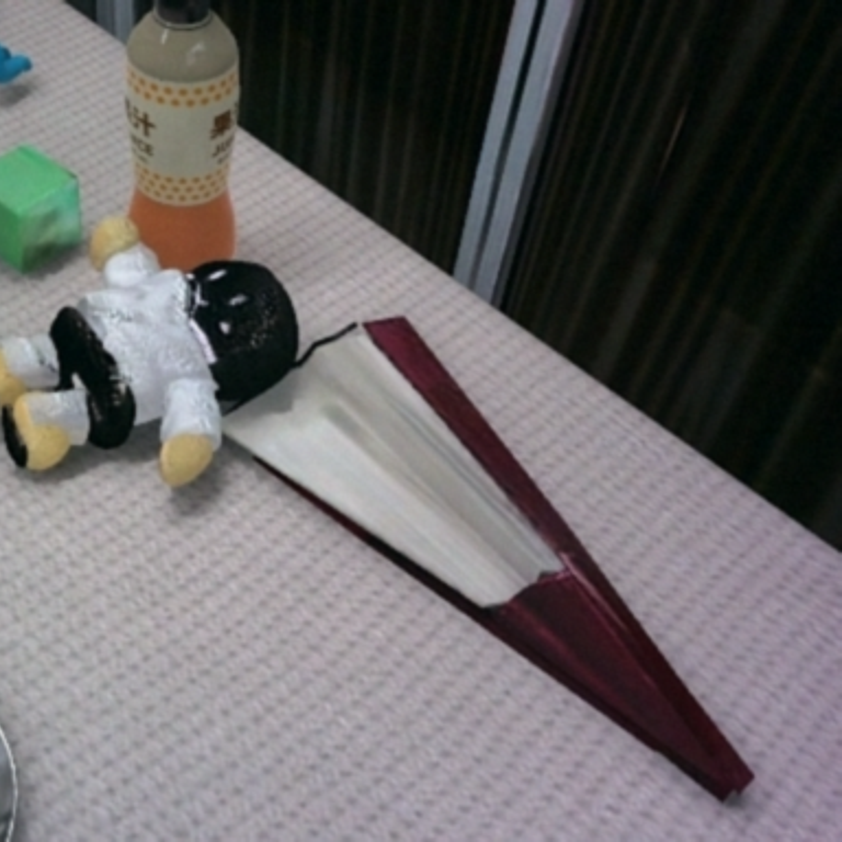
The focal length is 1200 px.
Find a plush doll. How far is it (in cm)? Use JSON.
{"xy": [143, 367], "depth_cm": 63.4}
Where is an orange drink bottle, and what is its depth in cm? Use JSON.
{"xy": [183, 66], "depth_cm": 62.9}
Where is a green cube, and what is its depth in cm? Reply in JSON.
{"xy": [36, 226], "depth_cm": 73.4}
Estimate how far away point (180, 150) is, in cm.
66.3
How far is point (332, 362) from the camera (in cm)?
69.9
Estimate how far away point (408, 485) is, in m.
0.651
